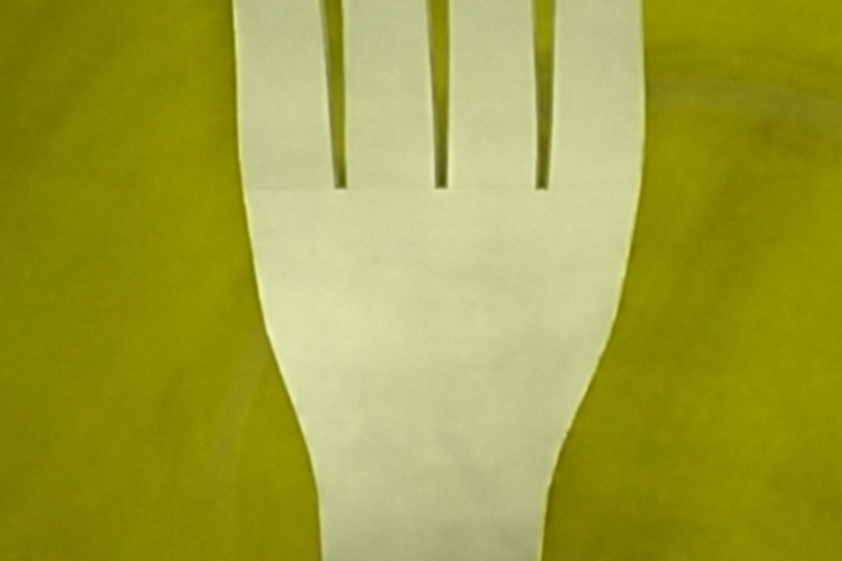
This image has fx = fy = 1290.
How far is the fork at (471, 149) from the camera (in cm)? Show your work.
True size ≈ 2.5 cm
Opposite edges: (239, 158), (643, 144)
Apparent size = √((643 − 239)² + (158 − 144)²) = 404 px
Distance from the camera = focal length × true size ÷ apparent size = 1290 × 2.5 ÷ 404 = 8.0 cm
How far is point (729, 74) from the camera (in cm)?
14.3
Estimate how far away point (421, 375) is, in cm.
7.7
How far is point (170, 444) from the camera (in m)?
0.145
